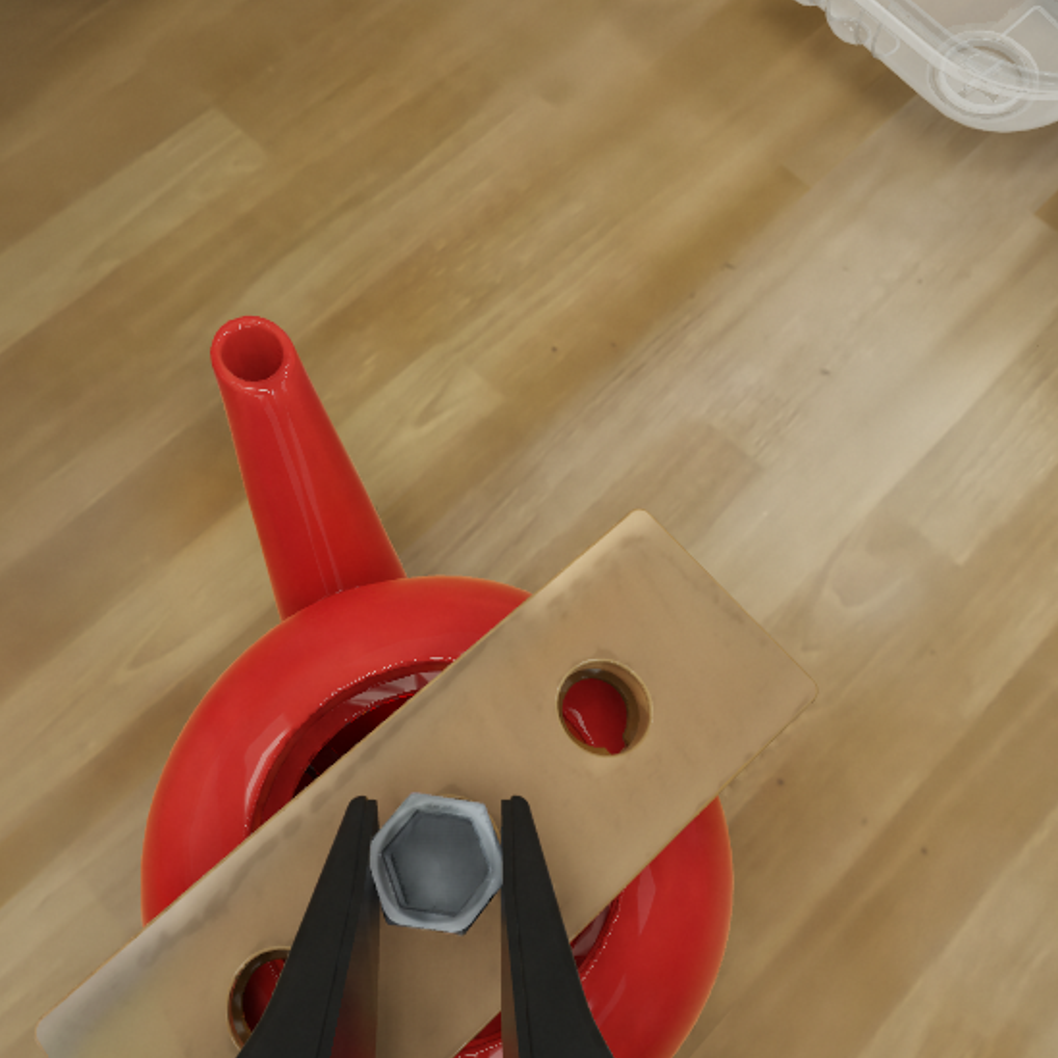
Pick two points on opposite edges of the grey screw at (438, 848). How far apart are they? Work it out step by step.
True span ≈ 1.4 cm
Opposite edges: (426, 930), (447, 798)
Span in pixels = √((447 - 426)² + (930 - 798)²) = 134 px
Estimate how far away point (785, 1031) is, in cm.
21.8
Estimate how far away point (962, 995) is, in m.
0.222
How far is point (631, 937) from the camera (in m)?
0.145
